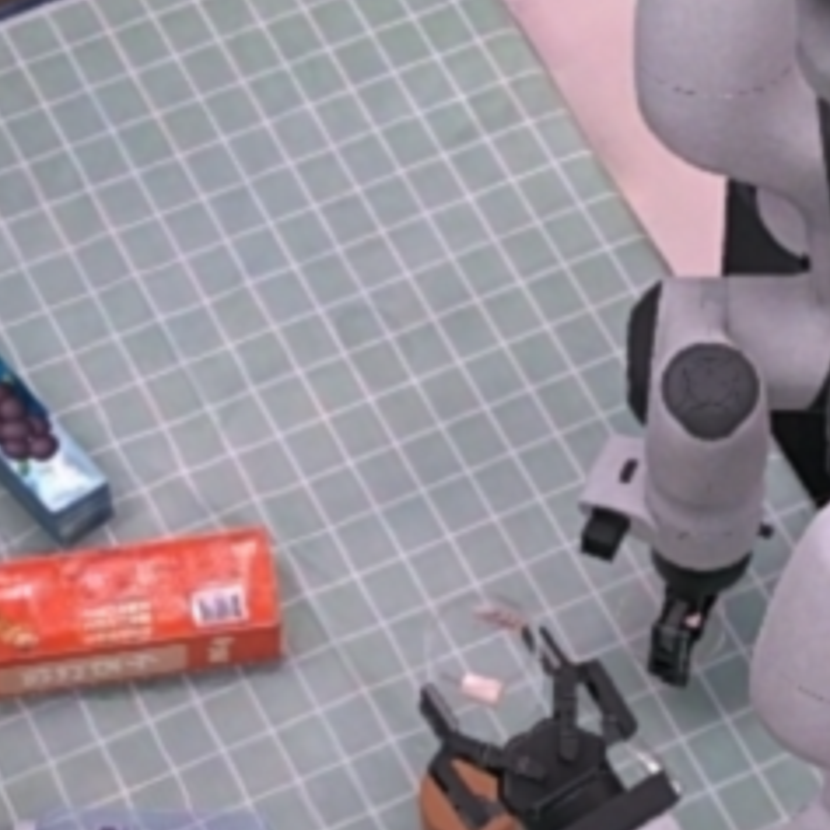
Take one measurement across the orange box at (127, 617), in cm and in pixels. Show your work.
True size: about 10.0 cm
Endpoints: (117, 546), (136, 679)
Apparent size = sqrt((136 - 117)^2 + (679 - 546)^2) = 134 px
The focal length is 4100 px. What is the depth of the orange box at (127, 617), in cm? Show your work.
Depth = focal length * true size / apparent size = 4100 * 10.0 / 134 = 306.0 cm
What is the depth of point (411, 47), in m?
3.401
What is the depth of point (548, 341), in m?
3.252
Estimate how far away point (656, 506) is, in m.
2.909
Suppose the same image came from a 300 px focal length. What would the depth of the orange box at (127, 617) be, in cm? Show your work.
Depth = focal length * true size / apparent size = 300 * 10.0 / 134 = 22.4 cm
